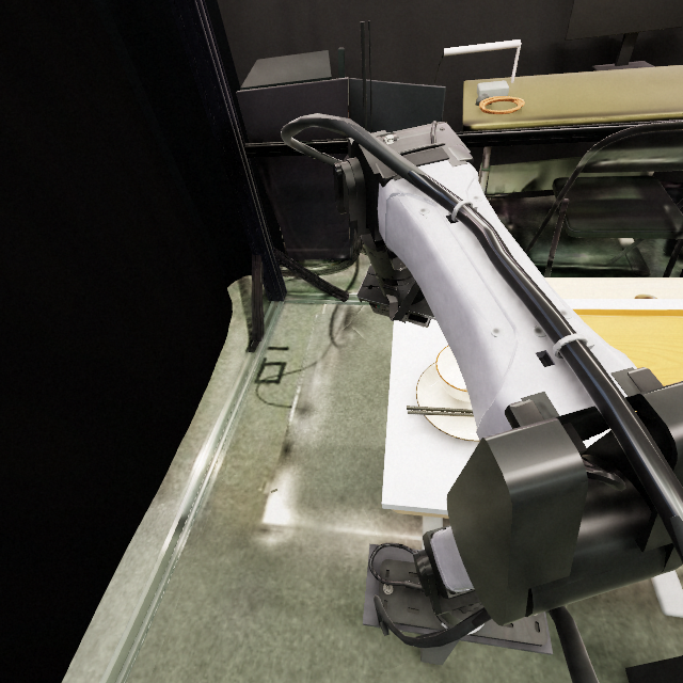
What's the distance from my viewpoint to the spot at column 589, row 140? Use m. Roughly is fine. Answer in JSON. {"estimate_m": 1.3}
How far does the camera sit from the spot at column 511, row 187? Use m. Roughly is fine. Answer in JSON. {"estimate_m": 2.0}
Where along the depth axis is the spot at column 153, row 105, counting from the camera? Use m. Roughly is fine. Answer in JSON. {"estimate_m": 1.4}
Which of these is closer to the viewer: the spot at column 512, row 607 or the spot at column 255, row 391? Answer in JSON. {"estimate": "spot at column 512, row 607"}
Please report the distance between the lens and the spot at column 348, row 523. Use m. Roughly is fine. Answer in JSON. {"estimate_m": 1.2}
Compute the norm of the vector from the spot at column 348, row 523 to the spot at column 153, row 105. Use m. Roughly is fine. Answer in JSON. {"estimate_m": 1.6}
